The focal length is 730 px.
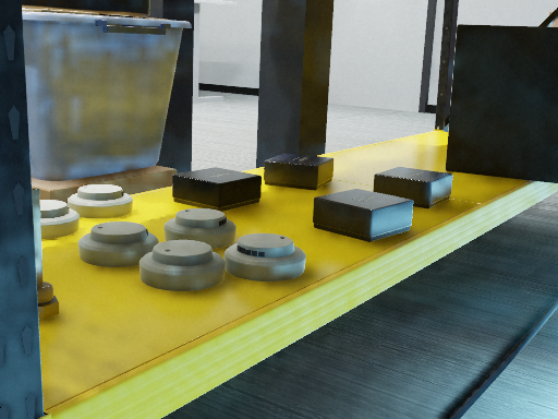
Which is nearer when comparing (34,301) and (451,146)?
(34,301)

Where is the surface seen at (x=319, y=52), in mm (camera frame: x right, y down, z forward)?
(110, -422, 1984)

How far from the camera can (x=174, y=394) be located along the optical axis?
64.8 cm

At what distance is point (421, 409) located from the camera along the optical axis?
1.03 m

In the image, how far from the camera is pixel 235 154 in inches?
123.77

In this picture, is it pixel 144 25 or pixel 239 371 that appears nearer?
pixel 239 371

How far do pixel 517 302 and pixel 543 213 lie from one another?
897mm

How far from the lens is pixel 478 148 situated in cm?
155.6

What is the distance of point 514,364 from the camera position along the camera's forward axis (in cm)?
118.8

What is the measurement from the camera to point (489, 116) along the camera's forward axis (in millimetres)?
1533

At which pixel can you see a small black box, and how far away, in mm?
(352,207), 1026 mm

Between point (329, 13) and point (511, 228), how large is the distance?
787mm

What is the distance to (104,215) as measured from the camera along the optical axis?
1088mm

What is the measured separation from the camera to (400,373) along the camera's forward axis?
1138mm

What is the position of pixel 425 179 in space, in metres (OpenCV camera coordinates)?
(0.247, -0.051, 1.240)

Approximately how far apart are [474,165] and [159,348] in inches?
42.29

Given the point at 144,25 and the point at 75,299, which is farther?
the point at 144,25

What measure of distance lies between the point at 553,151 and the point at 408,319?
0.47m
